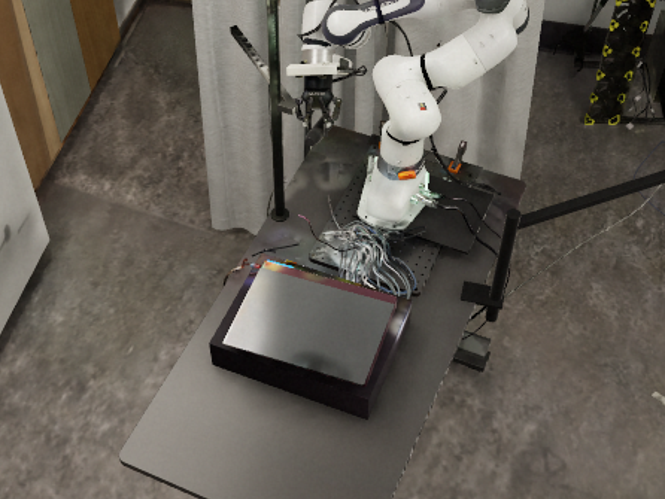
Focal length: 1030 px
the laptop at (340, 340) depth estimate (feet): 7.8
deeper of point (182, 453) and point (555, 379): point (555, 379)
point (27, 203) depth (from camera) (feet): 11.2
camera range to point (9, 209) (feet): 10.8
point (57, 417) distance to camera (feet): 10.9
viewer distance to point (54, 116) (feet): 12.5
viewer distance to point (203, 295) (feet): 11.9
